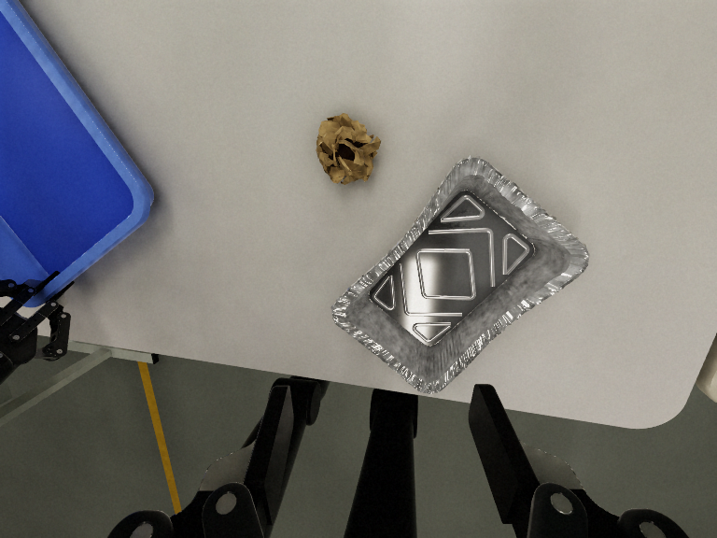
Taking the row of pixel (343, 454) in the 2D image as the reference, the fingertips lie above it.
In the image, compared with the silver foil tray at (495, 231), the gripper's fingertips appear lower.
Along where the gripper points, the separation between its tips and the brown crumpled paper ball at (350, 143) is 0.232 metres.
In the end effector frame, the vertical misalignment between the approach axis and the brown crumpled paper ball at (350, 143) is 0.068 metres up.
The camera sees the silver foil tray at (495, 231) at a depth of 0.355 metres.
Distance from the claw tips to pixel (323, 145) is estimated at 0.253 metres.
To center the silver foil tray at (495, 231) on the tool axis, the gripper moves 0.136 metres right and 0.020 metres down.
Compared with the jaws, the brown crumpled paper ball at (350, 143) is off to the left.
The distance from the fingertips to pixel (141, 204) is 0.365 metres.
